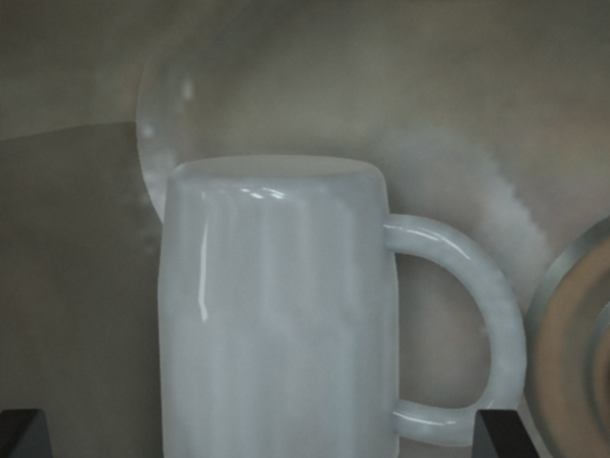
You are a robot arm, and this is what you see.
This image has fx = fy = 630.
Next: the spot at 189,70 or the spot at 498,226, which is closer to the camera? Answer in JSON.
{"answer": "spot at 498,226"}
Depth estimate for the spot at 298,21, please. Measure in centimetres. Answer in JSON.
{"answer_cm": 17.8}
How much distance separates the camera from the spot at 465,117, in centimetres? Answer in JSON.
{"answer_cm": 16.4}
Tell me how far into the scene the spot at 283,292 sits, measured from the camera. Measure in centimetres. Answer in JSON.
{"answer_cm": 13.8}
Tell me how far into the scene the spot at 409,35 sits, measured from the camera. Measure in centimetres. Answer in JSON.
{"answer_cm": 16.4}
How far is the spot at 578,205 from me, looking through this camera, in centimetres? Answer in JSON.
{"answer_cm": 15.8}
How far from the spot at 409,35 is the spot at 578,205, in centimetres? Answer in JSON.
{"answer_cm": 6.1}
